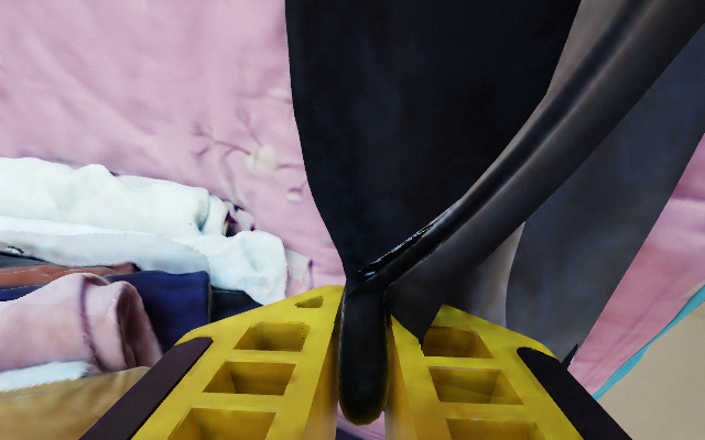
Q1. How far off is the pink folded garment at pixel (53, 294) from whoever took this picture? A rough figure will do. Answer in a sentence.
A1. From where the picture was taken, the pink folded garment at pixel (53, 294) is about 21 cm away.

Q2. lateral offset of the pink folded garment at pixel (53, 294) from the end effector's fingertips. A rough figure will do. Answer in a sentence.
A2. The lateral shift required before the jaws line up with the pink folded garment at pixel (53, 294) is 17 cm to the left.

